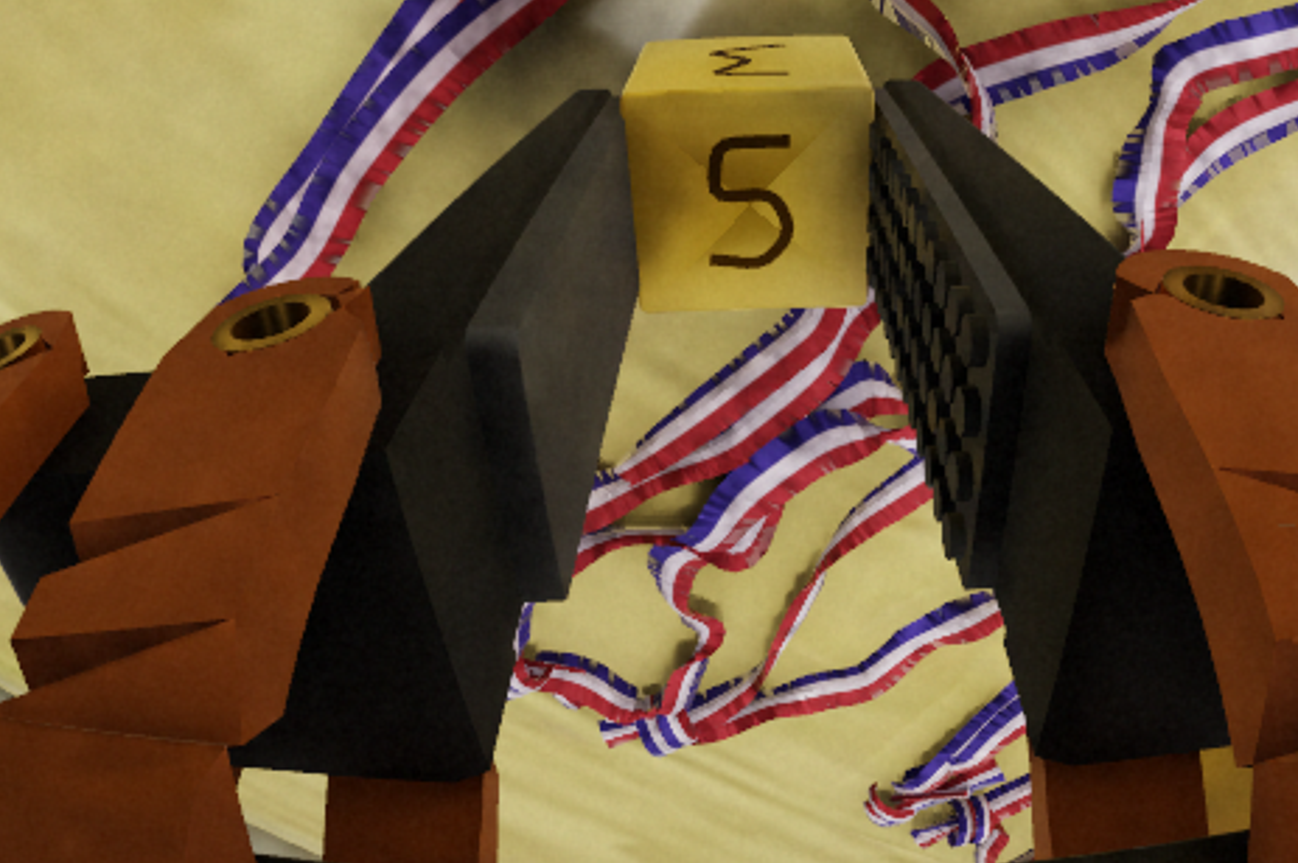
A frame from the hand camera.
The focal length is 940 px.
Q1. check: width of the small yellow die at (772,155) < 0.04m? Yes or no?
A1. Yes

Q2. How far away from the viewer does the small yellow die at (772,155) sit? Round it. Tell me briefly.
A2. From the viewpoint of this photo, the small yellow die at (772,155) is 0.09m away.

